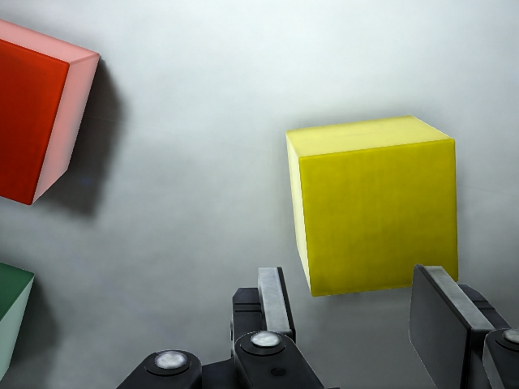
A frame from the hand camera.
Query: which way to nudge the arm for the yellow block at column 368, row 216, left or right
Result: right
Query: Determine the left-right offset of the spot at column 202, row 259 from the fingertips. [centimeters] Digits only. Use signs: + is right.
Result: -4.2
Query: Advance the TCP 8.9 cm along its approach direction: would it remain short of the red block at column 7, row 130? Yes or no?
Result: No
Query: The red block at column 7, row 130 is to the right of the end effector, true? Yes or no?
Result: No
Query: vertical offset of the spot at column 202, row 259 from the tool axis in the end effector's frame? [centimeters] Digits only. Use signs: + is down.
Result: +2.7
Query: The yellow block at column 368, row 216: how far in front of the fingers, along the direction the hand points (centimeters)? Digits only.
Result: 4.2
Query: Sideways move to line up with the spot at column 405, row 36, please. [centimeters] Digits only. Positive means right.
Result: +3.5
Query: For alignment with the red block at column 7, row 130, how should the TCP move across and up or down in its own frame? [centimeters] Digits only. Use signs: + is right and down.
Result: (-10.2, -3.7)
